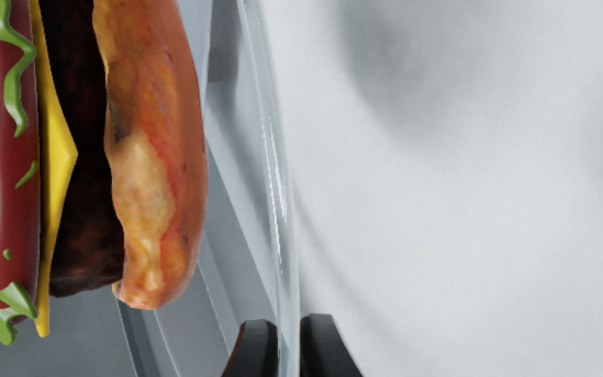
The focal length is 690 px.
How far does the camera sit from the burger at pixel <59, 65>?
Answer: Approx. 14.2 centimeters.
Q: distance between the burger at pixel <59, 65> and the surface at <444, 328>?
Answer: Approx. 16.6 centimeters.
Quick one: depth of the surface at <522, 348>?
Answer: Approx. 21.1 centimeters.
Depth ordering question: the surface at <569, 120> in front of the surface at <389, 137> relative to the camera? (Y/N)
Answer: Y.
